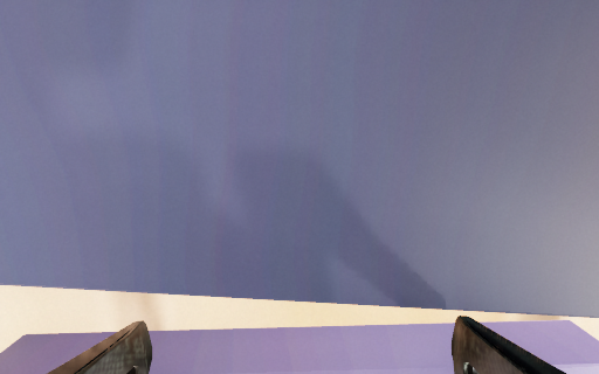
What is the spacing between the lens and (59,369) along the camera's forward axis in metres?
0.069

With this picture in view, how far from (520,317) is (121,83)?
0.514 ft

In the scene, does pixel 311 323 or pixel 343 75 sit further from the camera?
pixel 311 323

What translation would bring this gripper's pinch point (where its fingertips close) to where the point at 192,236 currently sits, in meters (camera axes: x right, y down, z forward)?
(-0.033, -0.030, 0.003)

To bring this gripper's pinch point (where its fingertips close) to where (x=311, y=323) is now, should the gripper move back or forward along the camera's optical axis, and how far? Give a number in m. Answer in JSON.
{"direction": "forward", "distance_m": 0.023}

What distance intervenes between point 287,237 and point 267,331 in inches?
1.58

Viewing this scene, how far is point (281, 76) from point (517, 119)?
6.8 centimetres

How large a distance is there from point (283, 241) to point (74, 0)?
88 mm

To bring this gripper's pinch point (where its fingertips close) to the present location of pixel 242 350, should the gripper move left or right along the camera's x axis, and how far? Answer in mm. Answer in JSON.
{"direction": "left", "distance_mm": 18}

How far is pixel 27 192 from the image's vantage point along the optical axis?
9.5 centimetres

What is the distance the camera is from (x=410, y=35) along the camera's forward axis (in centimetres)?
8.6

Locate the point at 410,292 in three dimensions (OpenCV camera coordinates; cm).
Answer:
(3.5, 3.3, 9.9)

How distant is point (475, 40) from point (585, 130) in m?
0.041

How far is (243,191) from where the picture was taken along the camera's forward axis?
3.71 inches

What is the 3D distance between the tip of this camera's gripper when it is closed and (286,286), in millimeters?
15

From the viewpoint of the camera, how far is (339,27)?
0.281 ft

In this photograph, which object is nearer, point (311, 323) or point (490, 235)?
point (490, 235)

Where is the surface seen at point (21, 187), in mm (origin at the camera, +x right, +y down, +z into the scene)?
(-84, 0, 95)

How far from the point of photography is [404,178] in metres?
0.093

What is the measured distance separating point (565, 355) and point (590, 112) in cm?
7.4

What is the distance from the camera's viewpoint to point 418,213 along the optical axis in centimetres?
9.5

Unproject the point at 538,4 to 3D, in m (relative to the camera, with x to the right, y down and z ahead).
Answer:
(0.064, -0.049, 0.084)

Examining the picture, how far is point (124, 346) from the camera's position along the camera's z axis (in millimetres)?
82

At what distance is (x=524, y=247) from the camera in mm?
96

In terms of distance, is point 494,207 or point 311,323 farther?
point 311,323
